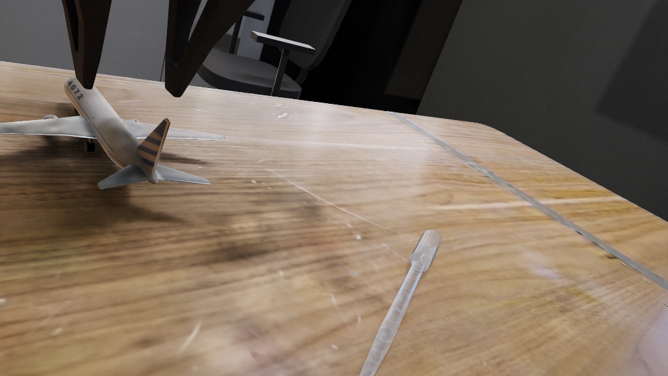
Range to the surface at (567, 68)? Use mm. Say it as you would aloud.
one thousand seven hundred thirty-five millimetres
Roughly how far is the grey toy airplane at (117, 139) from the clear plastic pipette at (385, 338) in the actual scene? Use mm. Say it as you would aloud.
one hundred sixty-one millimetres
Camera-to-surface at (528, 201) range? Use mm. Say it as you would aloud.
four hundred fifty-one millimetres
What's the depth to the grey toy airplane at (117, 139)? Use mm. Say it as you would aloud.
two hundred forty millimetres
Depth of the clear plastic pipette at (385, 338) from the viewer? Use mm. Say it as you would aloud.
one hundred ninety-five millimetres
Distance between the surface at (292, 365) and the surface at (286, 40) please
Use mm. Say it as you would aloud.
one thousand eight hundred seventy-eight millimetres
Estimate, in the real 3D scene, the distance from the surface at (567, 68) to the surface at (45, 328). Use mm. Say it as you would aloud.
one thousand eight hundred ninety-eight millimetres
